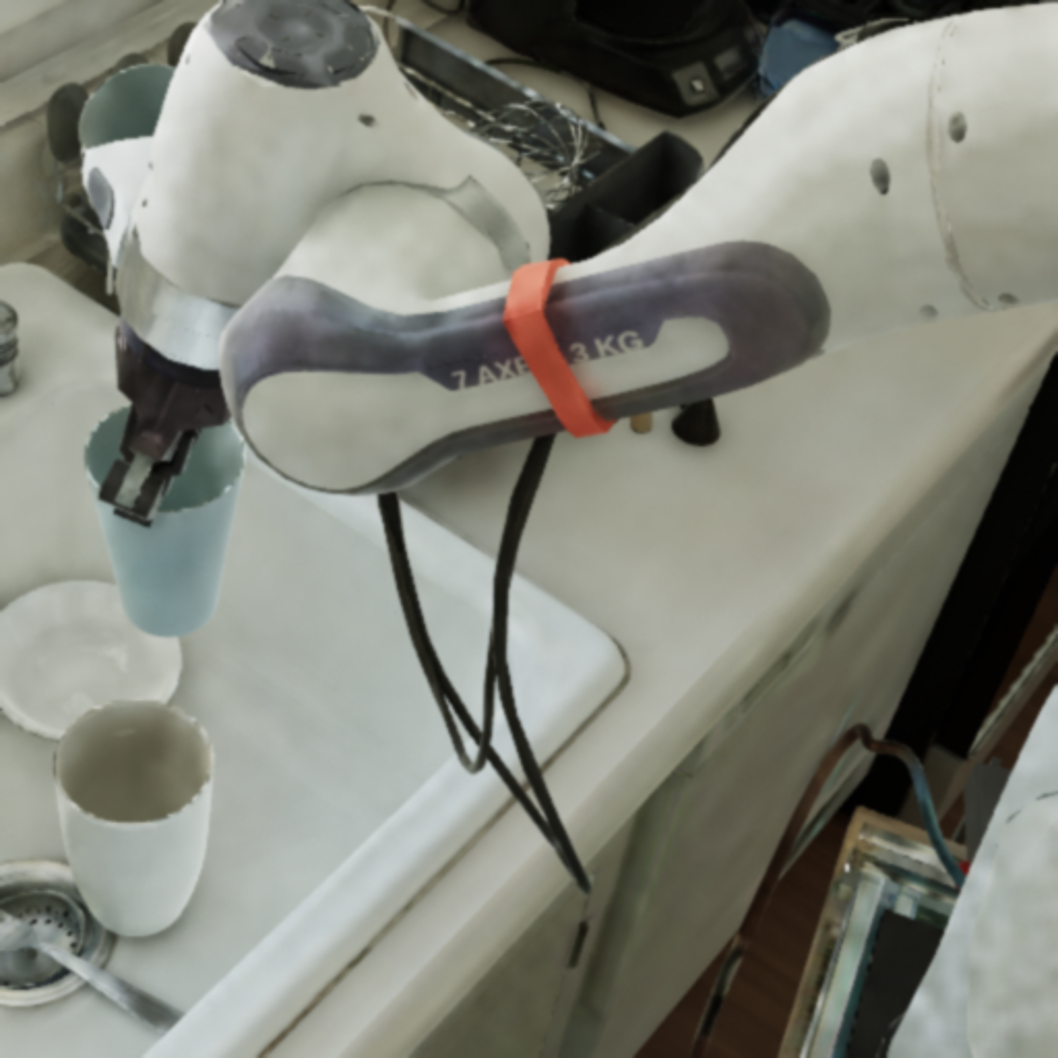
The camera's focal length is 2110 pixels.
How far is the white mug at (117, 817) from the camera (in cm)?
126.9
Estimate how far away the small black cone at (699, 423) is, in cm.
151.4
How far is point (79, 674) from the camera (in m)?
1.495
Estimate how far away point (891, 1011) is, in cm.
130.6
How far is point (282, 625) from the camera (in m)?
1.480
